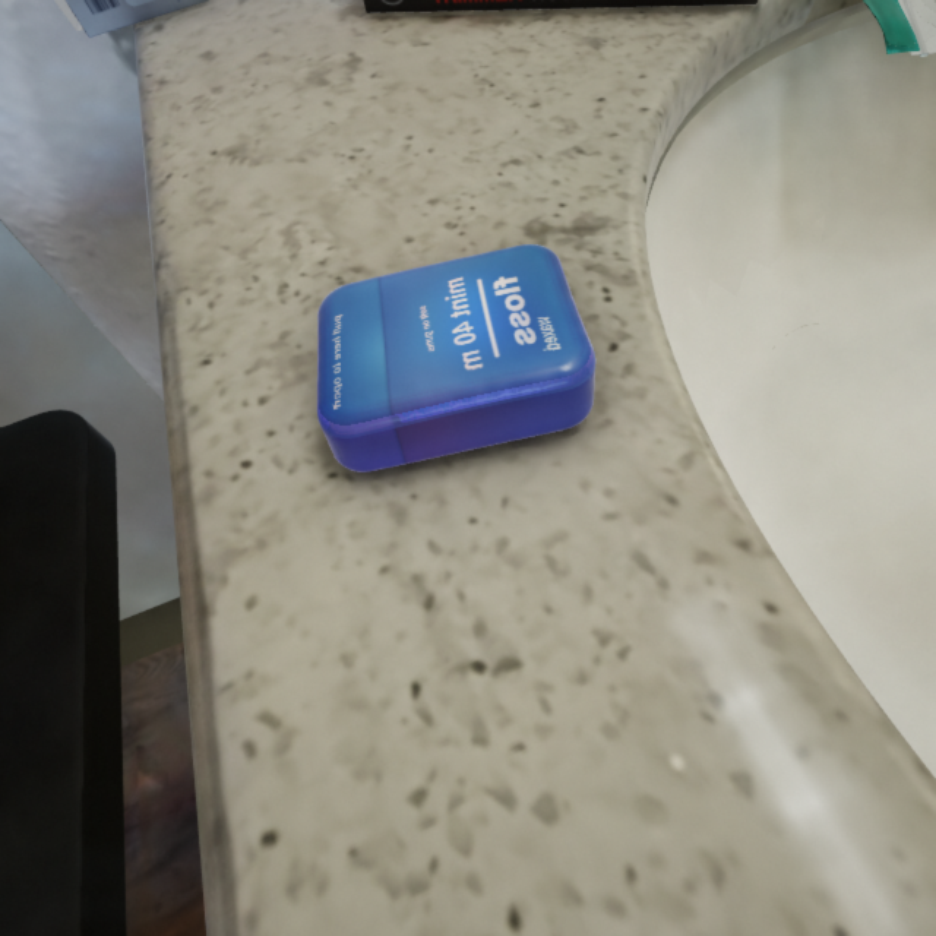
**Question:** How far should the jaws open to grab the blue floss box located at [386, 351]?
**Answer:** 2.0 inches

**Question:** Report the depth value at the blue floss box located at [386, 351].
**Answer:** 4.3 inches

